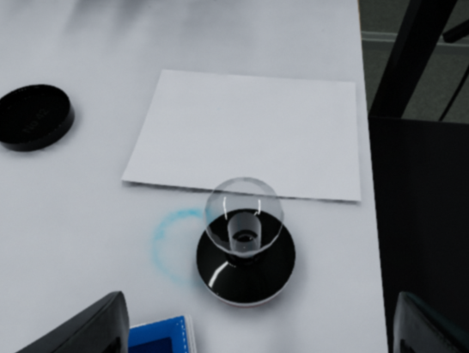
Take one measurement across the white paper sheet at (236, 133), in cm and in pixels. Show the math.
Real size ≈ 14.7 cm
Edges: (142, 127), (357, 142)
Apparent size = sqrt((357 - 142)^2 + (142 - 127)^2) = 216 px
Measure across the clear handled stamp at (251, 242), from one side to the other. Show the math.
Real size ≈ 5.0 cm
Edges: (198, 242), (293, 242)
Apparent size = 293 - 198 = 95 px
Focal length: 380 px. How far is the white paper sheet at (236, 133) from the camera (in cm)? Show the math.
Depth = focal length * real size / apparent size = 380 * 14.7 / 216 = 25.9 cm
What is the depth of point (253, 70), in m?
0.29
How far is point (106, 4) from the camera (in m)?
0.34
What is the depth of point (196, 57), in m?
0.30
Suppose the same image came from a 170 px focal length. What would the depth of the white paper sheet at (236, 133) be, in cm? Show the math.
Depth = focal length * real size / apparent size = 170 * 14.7 / 216 = 11.6 cm
